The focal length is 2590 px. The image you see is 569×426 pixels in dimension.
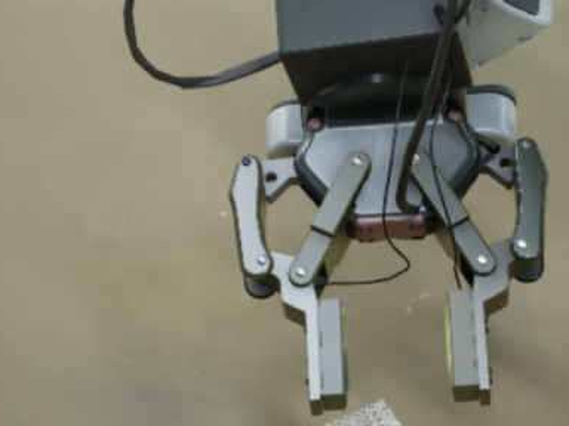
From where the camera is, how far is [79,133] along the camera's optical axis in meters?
1.416

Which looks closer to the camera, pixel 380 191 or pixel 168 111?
pixel 380 191

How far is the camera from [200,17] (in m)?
1.497

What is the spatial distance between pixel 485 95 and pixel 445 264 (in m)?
0.117

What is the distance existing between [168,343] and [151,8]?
0.926ft

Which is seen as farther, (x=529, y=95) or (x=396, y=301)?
(x=529, y=95)

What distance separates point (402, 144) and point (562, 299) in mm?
191

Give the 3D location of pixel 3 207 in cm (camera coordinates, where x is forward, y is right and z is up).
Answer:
(136.9, -14.8, 0.3)

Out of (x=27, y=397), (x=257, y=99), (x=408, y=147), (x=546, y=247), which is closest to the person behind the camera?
(x=408, y=147)

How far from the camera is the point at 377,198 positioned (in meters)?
1.154

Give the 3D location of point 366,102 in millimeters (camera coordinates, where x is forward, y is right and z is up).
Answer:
(1159, 37, 49)

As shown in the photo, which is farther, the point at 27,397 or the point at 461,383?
the point at 27,397

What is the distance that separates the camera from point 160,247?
4.414 feet

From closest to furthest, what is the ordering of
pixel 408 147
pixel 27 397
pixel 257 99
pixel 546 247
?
1. pixel 408 147
2. pixel 27 397
3. pixel 546 247
4. pixel 257 99

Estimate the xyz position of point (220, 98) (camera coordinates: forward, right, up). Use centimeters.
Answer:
(144.0, -3.6, 6.4)

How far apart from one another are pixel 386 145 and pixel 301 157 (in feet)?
0.126

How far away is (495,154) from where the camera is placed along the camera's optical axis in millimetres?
1165

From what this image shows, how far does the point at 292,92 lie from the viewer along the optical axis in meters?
1.444

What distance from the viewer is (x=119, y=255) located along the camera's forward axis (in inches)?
52.79

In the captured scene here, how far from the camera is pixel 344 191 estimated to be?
1150 millimetres

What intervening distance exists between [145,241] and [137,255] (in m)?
0.011

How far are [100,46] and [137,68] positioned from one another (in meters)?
0.030

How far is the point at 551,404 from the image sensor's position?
125.8cm
